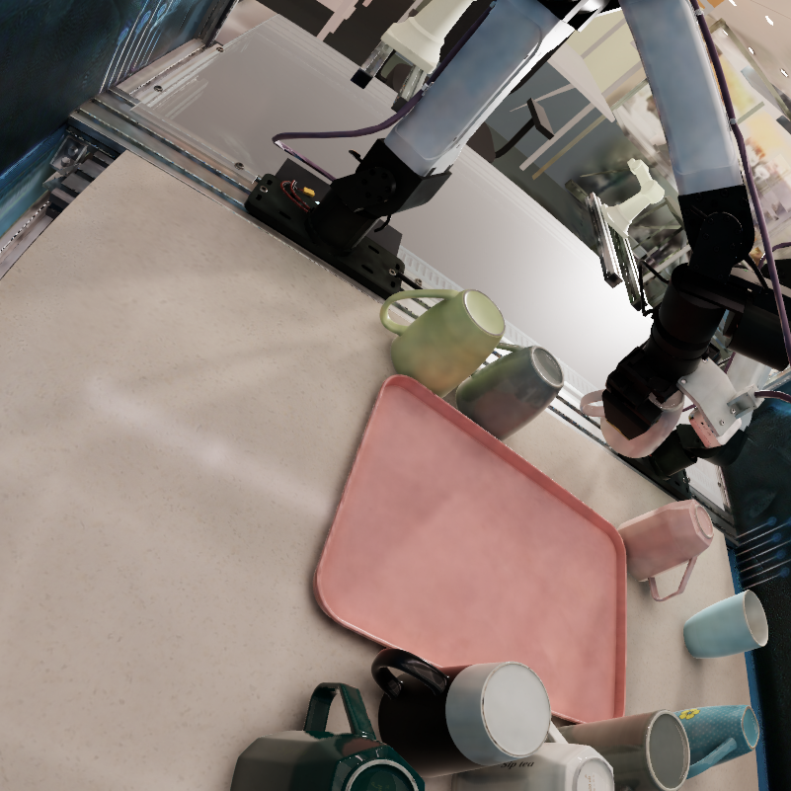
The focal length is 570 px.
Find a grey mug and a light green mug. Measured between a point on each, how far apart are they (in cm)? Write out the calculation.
Grey mug: at (529, 389), depth ≈ 57.2 cm
Light green mug: at (418, 351), depth ≈ 55.9 cm
Difference across the image ≈ 11.8 cm
Depth difference = 57.2 − 55.9 = 1.3 cm
Straight-line distance = √(difference across the image² + depth difference²) = √(11.8² + 1.3²) = 11.9 cm
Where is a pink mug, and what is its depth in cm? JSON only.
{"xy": [692, 531], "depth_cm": 64.1}
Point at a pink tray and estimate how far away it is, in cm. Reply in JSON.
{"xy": [500, 554], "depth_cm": 55.4}
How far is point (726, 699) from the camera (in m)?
0.730
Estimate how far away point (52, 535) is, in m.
0.293
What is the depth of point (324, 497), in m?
0.453
